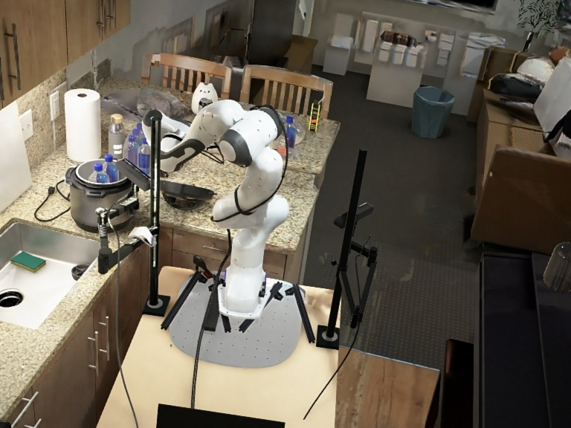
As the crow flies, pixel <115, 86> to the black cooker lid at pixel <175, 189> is 3.4 ft.
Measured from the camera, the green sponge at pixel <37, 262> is 9.0 ft away.
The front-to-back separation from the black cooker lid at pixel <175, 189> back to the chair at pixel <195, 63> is 3.1 ft.
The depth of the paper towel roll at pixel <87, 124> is 10.1 ft.
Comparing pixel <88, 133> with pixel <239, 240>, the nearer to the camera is pixel <239, 240>.
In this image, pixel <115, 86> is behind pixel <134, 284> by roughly 2.3 ft.
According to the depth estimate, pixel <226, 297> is 8.1 ft from the camera.
